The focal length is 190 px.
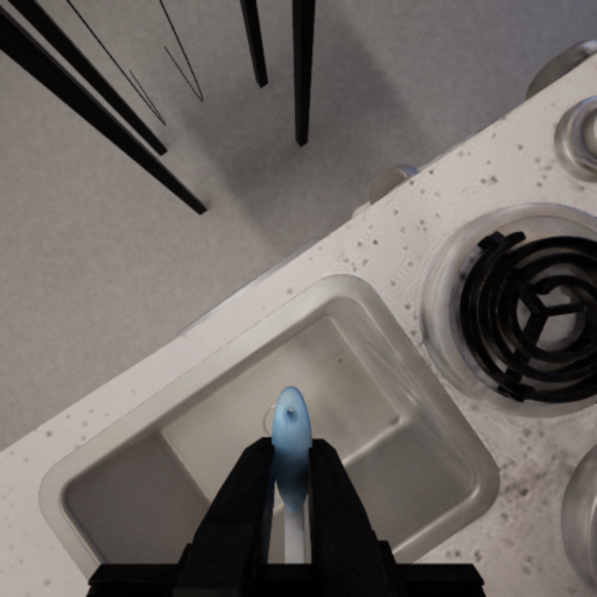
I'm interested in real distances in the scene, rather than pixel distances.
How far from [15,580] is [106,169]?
1061 mm

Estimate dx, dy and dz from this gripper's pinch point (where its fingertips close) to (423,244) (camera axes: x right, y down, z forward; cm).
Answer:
(8.6, -11.1, 3.9)

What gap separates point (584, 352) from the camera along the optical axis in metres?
0.108

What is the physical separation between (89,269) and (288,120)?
949 mm

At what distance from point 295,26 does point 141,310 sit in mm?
926

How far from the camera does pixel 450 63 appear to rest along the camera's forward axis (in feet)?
2.390

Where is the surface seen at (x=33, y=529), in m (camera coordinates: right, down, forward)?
(-0.178, 0.156, 0.130)

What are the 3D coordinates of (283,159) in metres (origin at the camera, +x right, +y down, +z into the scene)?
(-0.055, -0.529, 0.732)

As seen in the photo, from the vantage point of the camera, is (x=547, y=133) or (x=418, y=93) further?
(x=418, y=93)

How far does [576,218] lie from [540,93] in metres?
0.088

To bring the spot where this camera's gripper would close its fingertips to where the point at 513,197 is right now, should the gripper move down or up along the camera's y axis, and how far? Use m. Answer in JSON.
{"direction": "up", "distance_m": 0.142}

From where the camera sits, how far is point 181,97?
2.408ft

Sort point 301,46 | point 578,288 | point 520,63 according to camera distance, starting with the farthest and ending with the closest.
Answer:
point 520,63
point 301,46
point 578,288

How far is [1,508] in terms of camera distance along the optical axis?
130 mm

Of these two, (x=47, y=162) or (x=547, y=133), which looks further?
(x=47, y=162)

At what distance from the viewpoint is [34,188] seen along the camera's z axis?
738mm

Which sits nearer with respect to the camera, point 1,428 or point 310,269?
point 310,269

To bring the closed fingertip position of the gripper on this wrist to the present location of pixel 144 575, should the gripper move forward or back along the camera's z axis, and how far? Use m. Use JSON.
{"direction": "back", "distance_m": 0.040}

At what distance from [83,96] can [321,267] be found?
0.517 metres

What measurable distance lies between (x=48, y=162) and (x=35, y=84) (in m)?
0.302

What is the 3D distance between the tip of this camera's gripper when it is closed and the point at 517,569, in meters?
0.185

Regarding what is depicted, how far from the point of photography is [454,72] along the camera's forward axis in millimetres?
728

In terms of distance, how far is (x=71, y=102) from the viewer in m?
0.314

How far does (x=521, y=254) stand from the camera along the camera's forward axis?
11.0cm

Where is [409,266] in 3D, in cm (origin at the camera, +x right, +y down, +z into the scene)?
(7.4, -2.1, 12.8)

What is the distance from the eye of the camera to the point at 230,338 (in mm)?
129

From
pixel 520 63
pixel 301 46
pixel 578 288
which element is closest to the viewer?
pixel 578 288
